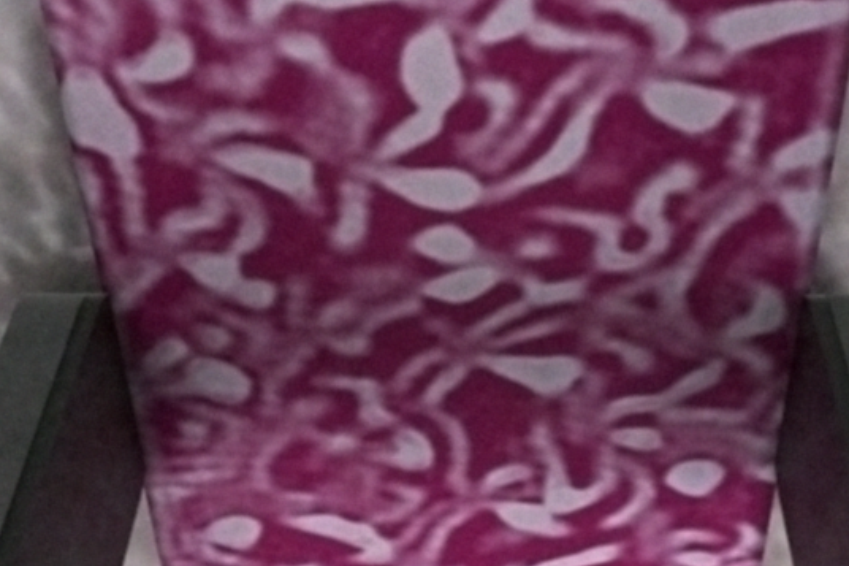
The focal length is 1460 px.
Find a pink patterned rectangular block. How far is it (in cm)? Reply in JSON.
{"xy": [347, 300], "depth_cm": 11.9}
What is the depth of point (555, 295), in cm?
11.9
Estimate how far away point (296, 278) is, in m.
0.12
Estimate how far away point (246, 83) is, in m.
0.11
